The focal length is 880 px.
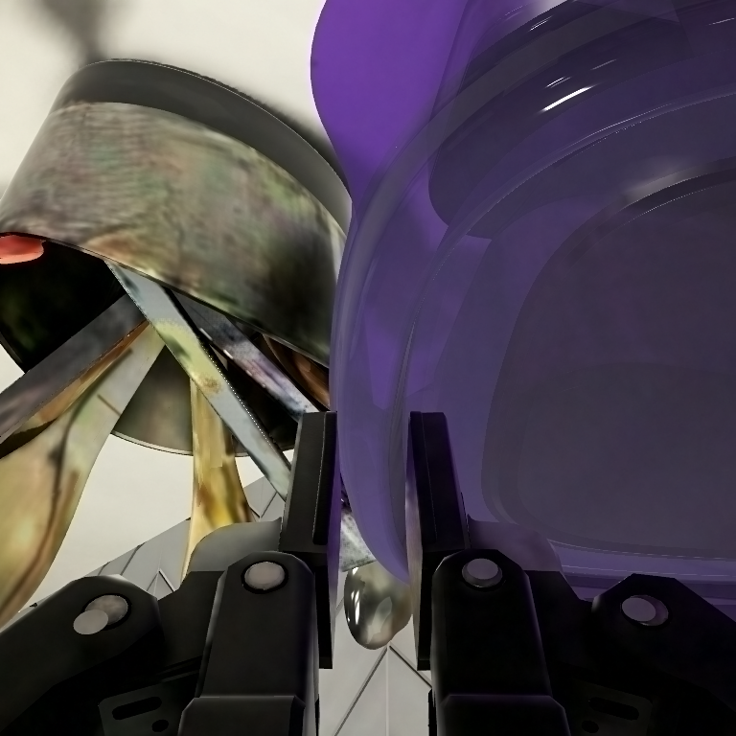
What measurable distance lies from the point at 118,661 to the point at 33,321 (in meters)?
0.361

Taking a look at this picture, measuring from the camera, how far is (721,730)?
0.299 feet

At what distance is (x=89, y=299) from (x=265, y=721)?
413 mm

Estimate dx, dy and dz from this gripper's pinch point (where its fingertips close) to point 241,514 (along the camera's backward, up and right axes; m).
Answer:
(-0.324, -0.064, -0.069)

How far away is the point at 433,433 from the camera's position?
13.9 cm

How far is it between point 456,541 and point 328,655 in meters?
0.026

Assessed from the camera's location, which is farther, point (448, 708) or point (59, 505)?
point (59, 505)

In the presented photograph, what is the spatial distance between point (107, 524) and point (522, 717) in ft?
2.700

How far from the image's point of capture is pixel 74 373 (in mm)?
416

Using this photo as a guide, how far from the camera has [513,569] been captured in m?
0.107

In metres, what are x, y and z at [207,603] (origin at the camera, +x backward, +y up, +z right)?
(-0.110, -0.029, -0.020)

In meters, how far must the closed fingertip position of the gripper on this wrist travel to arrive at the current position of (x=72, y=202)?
0.268

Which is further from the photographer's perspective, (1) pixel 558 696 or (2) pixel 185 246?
(2) pixel 185 246

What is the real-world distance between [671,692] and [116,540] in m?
0.846

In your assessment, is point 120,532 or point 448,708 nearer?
point 448,708

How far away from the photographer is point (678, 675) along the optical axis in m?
0.094

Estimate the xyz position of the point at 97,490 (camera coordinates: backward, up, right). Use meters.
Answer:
(-0.802, -0.111, -0.247)

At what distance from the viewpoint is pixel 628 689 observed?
0.100m

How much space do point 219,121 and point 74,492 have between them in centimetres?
19.6

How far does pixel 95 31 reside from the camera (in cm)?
44.4

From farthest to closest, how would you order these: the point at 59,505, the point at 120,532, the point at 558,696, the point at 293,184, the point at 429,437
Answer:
the point at 120,532 → the point at 293,184 → the point at 59,505 → the point at 429,437 → the point at 558,696

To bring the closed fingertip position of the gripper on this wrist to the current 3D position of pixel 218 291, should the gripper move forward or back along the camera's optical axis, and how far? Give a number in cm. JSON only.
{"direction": "forward", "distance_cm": 21.8}

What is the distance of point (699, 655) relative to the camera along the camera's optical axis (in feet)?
0.313

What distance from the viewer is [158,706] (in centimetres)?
10.2

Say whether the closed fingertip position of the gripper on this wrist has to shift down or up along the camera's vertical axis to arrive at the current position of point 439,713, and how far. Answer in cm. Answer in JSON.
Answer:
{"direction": "down", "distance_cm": 2.0}

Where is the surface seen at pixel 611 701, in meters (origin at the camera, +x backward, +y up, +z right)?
(-0.101, -0.038, 0.028)

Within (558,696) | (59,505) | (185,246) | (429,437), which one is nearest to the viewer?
(558,696)
